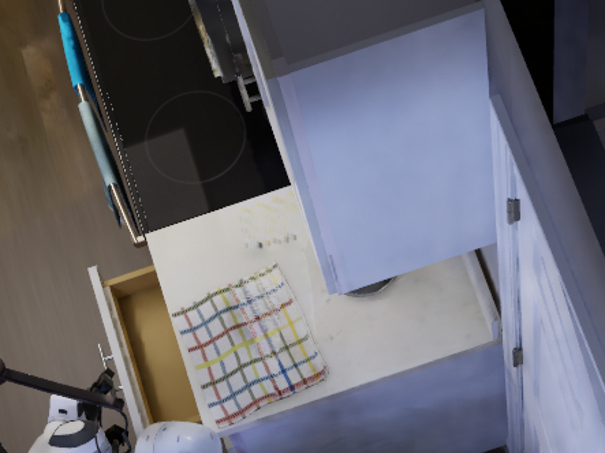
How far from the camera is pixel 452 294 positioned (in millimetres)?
4173

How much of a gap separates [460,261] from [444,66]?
1.26 metres

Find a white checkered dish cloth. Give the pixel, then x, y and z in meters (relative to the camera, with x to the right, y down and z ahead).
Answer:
[275,341], at (-0.058, 0.244, 4.175)

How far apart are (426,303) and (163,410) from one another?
0.64m

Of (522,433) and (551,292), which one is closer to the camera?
(551,292)

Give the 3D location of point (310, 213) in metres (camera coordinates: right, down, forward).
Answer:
(0.014, -0.022, 3.330)

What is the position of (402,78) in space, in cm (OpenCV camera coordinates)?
(15.0, -22.3, 297.7)

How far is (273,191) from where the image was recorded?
430.8 cm

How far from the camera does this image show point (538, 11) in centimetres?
541.9

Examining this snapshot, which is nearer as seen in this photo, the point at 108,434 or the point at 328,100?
the point at 328,100

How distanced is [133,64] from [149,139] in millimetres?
195

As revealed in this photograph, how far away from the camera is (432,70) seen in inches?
117.46

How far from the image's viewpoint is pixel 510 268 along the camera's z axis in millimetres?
3543

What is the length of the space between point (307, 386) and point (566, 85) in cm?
122.5

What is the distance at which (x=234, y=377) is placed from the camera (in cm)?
415.4

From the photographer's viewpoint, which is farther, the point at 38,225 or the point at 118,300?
the point at 38,225

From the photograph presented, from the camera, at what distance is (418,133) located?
3.17 metres

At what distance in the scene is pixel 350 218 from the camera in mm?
3394
